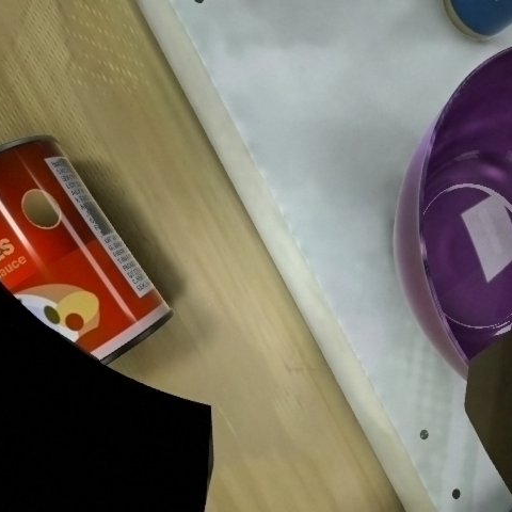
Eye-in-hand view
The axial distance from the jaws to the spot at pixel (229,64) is 6 in.
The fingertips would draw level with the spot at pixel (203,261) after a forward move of 6 in.
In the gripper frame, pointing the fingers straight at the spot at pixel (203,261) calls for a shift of 2 in left and 1 in down.
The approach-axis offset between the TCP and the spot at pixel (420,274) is 3 in.
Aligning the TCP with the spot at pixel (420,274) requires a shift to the right.
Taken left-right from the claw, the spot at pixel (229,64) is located 1 in left.
